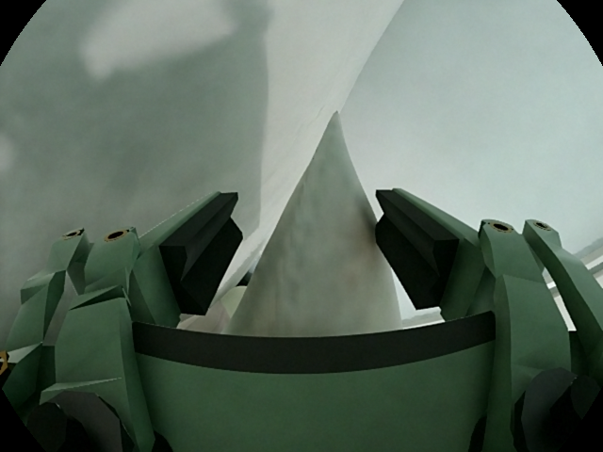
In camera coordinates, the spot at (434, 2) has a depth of 22 cm.
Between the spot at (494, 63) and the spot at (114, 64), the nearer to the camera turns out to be the spot at (114, 64).
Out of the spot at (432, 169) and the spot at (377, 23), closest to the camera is the spot at (377, 23).
